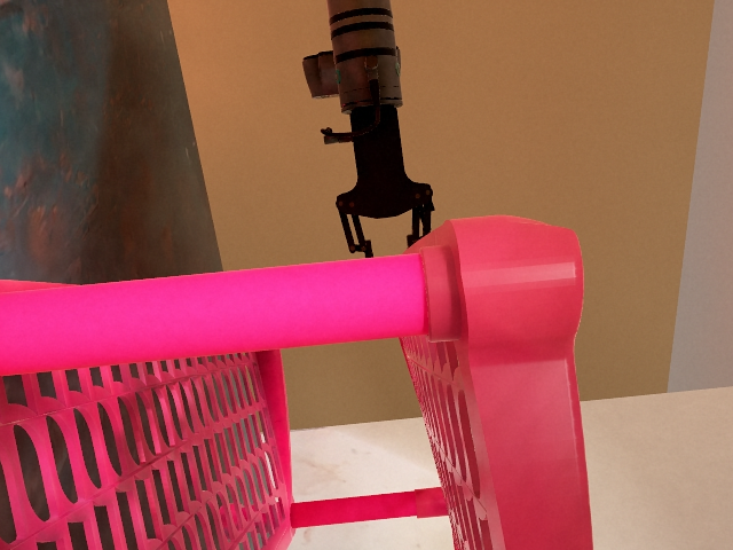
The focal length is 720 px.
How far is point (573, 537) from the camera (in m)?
0.204
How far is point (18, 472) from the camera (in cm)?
27.9
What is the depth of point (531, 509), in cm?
20.6
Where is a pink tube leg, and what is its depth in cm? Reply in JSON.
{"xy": [377, 510], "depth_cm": 76.1}
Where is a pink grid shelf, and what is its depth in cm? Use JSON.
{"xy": [528, 437], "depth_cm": 20.9}
